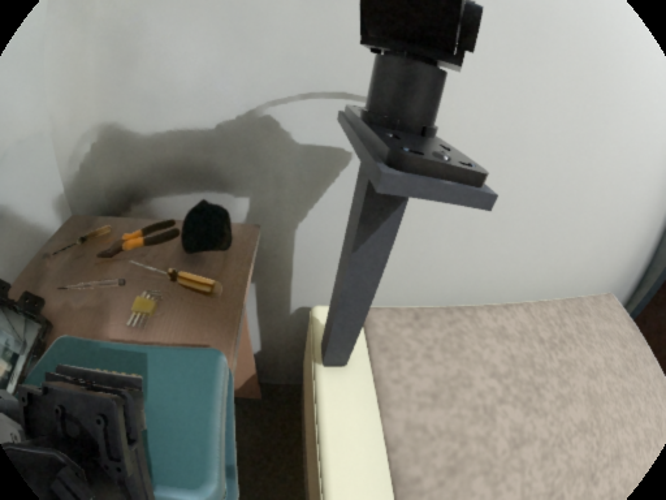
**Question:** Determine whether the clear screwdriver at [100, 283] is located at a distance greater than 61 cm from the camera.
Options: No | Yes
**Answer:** No

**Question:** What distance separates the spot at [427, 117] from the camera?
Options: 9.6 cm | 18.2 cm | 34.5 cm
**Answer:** 18.2 cm

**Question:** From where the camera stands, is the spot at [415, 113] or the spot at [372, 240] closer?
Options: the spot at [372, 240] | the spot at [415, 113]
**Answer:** the spot at [415, 113]

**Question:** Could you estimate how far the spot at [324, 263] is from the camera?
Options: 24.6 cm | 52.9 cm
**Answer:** 52.9 cm

